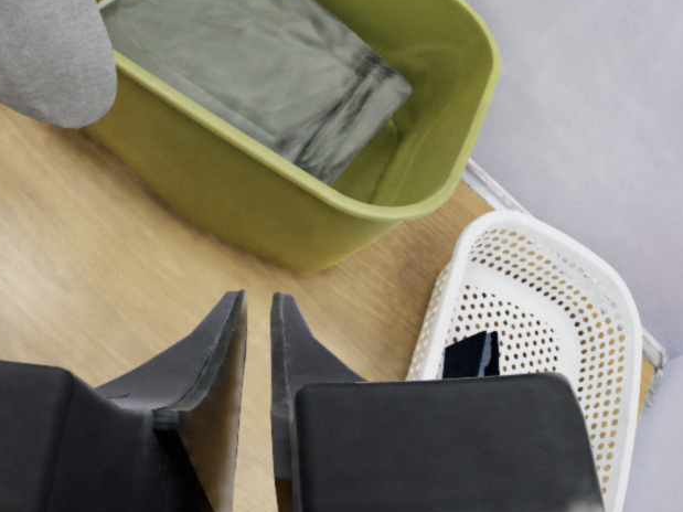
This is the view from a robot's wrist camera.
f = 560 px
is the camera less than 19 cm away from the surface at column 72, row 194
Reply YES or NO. NO.
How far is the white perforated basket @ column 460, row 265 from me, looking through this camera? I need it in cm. 46.4 cm.
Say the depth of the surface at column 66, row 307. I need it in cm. 41.5 cm.
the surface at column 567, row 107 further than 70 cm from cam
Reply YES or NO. NO.
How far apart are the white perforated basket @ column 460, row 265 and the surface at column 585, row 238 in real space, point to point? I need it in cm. 27.0 cm.
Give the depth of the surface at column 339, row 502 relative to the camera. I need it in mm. 33 mm.
